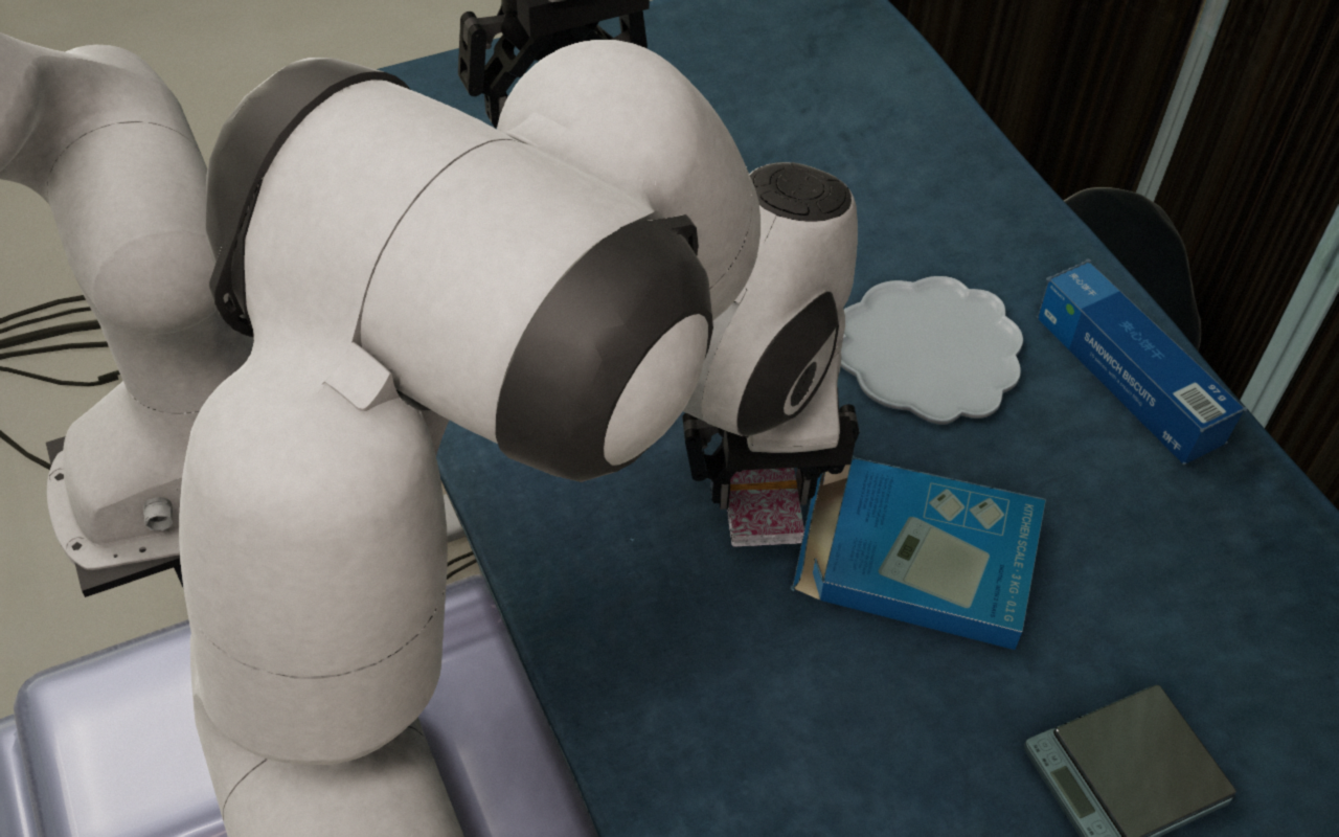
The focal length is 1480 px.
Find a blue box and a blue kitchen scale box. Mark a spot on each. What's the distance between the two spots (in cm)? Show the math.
Blue box: pixel (1180, 397), depth ≈ 132.4 cm
Blue kitchen scale box: pixel (872, 523), depth ≈ 125.8 cm
Gap across the image ≈ 30.5 cm
Depth gap = 132.4 − 125.8 = 6.6 cm
Total distance = √(gap across the image² + depth gap²) = √(30.5² + 6.6²) = 31.2 cm
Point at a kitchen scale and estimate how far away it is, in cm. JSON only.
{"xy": [1148, 741], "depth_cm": 114.9}
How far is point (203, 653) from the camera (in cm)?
61.9
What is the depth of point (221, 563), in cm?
56.1
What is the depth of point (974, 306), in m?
1.457
